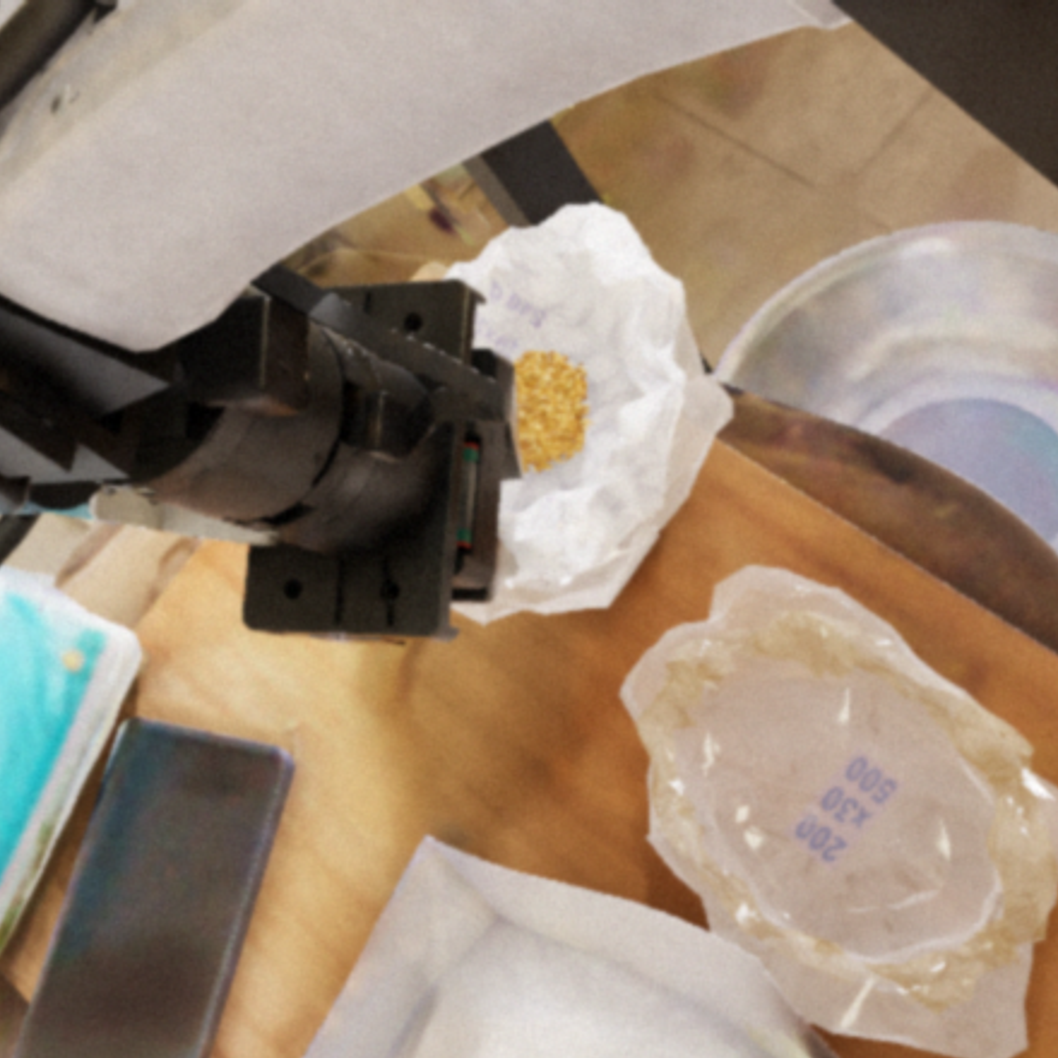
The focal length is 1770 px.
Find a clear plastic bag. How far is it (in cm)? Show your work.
Position in the image: (866, 912)
Opposite edges: (658, 642), (1026, 983)
Apparent size = sqrt((1026 - 658)^2 + (983 - 642)^2) = 502 px
Actual size: about 15.2 cm
Distance from the camera = focal length * actual size / apparent size = 1770 * 15.2 / 502 = 53.6 cm
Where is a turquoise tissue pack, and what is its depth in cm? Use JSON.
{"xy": [30, 684], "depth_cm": 64.8}
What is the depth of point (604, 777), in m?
0.596
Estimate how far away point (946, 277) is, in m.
1.299
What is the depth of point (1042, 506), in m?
1.289
